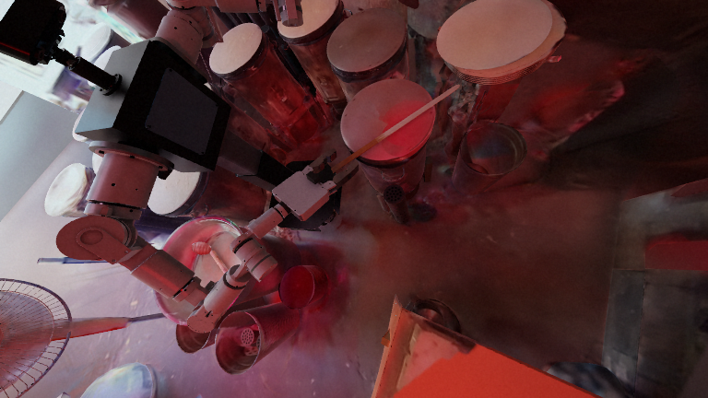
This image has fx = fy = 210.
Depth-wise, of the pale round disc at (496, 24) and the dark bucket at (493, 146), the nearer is the pale round disc.
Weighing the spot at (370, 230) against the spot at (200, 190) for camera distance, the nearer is the spot at (200, 190).
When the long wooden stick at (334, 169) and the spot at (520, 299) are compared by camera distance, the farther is the spot at (520, 299).
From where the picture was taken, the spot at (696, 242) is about eighty-two centimetres away.
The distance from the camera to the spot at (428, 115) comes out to eighty centimetres.
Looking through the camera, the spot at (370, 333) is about one hundred thirty-seven centimetres away.
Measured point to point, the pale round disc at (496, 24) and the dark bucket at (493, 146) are sixty-three centimetres apart.
